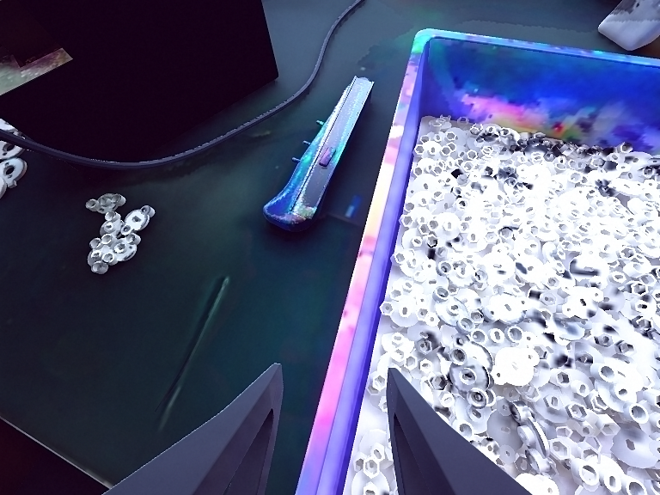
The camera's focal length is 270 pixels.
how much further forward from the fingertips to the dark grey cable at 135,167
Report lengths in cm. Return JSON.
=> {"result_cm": 9.2}
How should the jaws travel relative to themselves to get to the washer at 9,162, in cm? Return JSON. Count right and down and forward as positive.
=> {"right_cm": -29.6, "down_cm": -7.2, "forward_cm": 16.1}
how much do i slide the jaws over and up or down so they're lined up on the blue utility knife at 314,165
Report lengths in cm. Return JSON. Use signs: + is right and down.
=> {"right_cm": -2.0, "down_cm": -7.1}
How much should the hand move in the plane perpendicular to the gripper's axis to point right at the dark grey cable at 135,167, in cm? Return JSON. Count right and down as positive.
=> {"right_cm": -12.9, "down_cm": -7.2}
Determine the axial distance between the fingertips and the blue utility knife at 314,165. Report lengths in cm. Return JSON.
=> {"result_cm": 13.9}
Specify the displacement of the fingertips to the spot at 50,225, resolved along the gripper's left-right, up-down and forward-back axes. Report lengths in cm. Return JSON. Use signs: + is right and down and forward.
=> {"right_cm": -23.6, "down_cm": -2.4, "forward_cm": 12.5}
